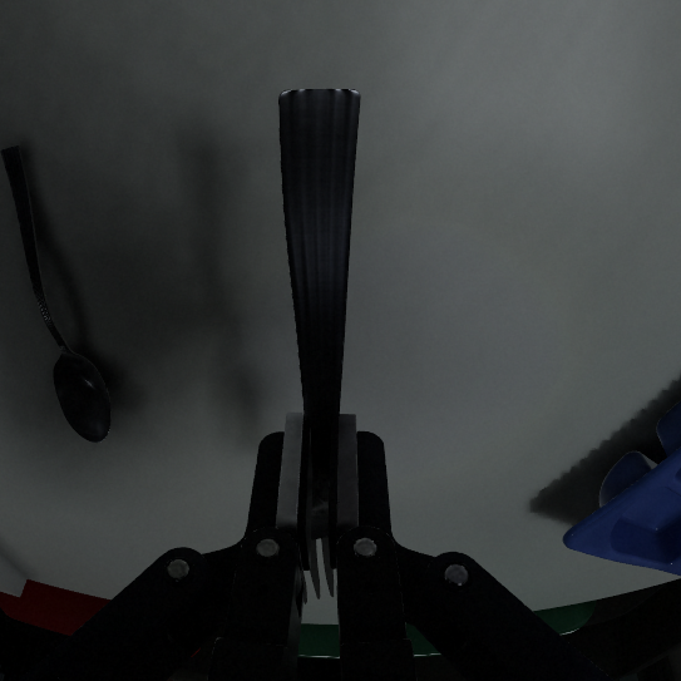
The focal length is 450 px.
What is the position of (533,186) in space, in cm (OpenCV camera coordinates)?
(8.7, -7.0, 18.2)

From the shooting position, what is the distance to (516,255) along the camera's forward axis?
202 millimetres

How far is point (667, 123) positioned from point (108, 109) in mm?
257

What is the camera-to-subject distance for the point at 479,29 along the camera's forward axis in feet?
0.472

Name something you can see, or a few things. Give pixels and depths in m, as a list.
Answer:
- silver cutlery [302, 112]: 0.075 m

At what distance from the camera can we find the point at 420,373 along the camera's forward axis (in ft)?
0.803

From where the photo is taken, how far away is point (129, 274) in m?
0.210

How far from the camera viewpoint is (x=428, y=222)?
0.195m

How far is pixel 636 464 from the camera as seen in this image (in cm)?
26.8

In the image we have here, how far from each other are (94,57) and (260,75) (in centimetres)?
7.6

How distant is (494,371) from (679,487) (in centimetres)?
17.6

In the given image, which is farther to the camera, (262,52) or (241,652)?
(262,52)

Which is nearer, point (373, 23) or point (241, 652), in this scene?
point (241, 652)

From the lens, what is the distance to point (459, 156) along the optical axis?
17.6cm

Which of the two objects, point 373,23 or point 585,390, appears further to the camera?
point 585,390

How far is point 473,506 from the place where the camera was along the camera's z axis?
32.2 centimetres

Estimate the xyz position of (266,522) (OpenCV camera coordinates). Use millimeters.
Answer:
(-17, 41, 95)

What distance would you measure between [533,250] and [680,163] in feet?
0.311
